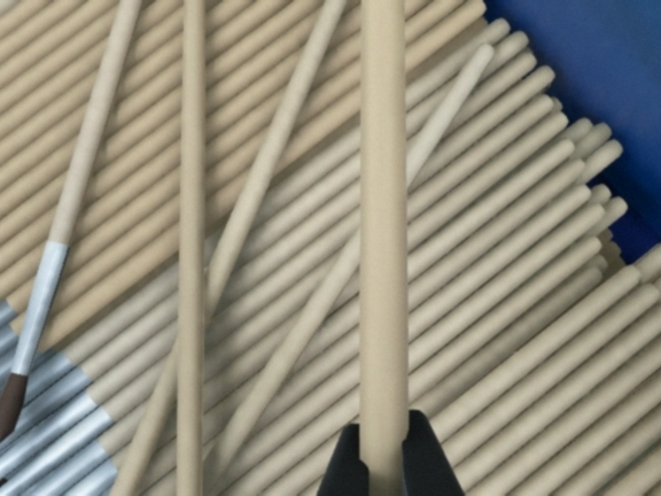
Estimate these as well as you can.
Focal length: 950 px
<question>does the camera sit more than 0.6 meters from the paintbrush at (x=510, y=156)</question>
<answer>no</answer>
<question>how far away is the paintbrush at (x=510, y=156) from the spot at pixel (x=24, y=100)
Give it in metres. A rough figure will do. Digits only.</question>
<answer>0.14</answer>
<question>what depth is the spot at pixel (x=520, y=28) at
Give it in metres. A rough figure will do. Digits only.</question>
<answer>0.27</answer>
<question>Is the spot at pixel (x=197, y=263) in excess of 0.56 meters from the lens?</question>
<answer>no</answer>
<question>How far from the camera would you say the spot at pixel (x=434, y=268) is, in metres? A rough figure will do. Digits only.</question>
<answer>0.25</answer>
<question>Which one is deeper in the image, the spot at pixel (x=660, y=92) or the spot at pixel (x=24, y=100)?</question>
<answer>spot at pixel (x=24, y=100)</answer>
<question>I'd like the distance from the camera to the spot at pixel (x=318, y=417). Give it in metres. A rough figure will do. Digits only.</question>
<answer>0.25</answer>
<question>How far away does the spot at pixel (x=328, y=373) sit from the point where this was shot, in metres? A rough figure will do. Digits only.</question>
<answer>0.25</answer>
